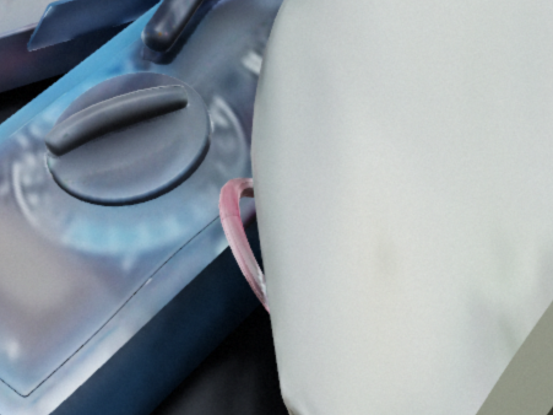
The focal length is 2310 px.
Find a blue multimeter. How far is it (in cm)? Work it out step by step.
Position in the image: (75, 201)
Opposite edges: (22, 108), (215, 348)
Size in pixels = √((215 − 22)² + (348 − 108)²) = 308 px
Physical size ≈ 6.5 cm
Depth = focal length × physical size ÷ size in pixels = 2310 × 6.5 ÷ 308 = 48.8 cm
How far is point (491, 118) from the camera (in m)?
0.42
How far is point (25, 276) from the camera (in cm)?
46.1
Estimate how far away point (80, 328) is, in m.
0.45
